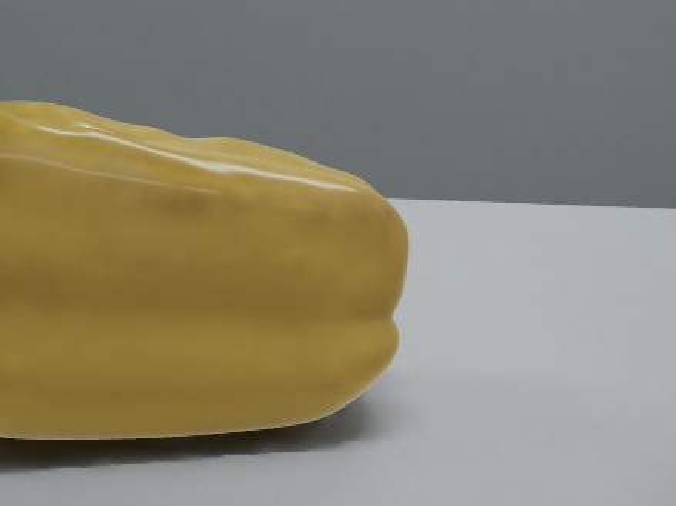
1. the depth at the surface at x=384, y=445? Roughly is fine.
Around 29 cm.
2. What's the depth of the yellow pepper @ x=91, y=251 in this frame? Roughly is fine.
Maybe 26 cm.
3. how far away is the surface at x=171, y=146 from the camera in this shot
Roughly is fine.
It's roughly 29 cm from the lens.
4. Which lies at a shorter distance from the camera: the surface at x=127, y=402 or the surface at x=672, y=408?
It looks like the surface at x=127, y=402 is nearer.
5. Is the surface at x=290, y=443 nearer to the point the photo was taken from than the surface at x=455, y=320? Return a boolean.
True
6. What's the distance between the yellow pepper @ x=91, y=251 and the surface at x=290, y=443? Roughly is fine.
Best guess: 5 cm.
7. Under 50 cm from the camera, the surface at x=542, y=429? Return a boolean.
True
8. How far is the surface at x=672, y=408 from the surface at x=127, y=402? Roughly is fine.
Close to 11 cm.
